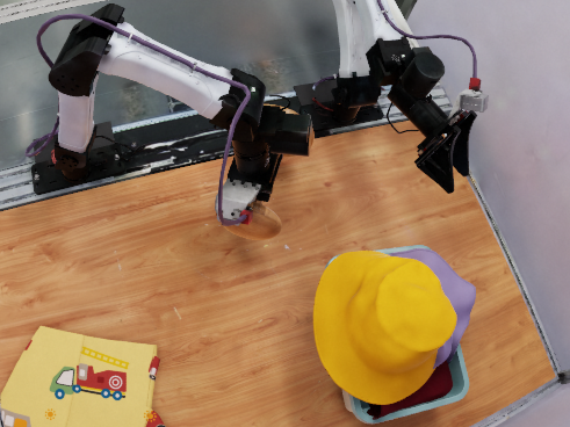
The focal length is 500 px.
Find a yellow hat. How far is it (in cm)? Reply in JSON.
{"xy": [373, 299], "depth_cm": 71.5}
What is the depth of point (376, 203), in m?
1.09
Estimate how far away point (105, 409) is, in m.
0.78
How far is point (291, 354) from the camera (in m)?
0.91
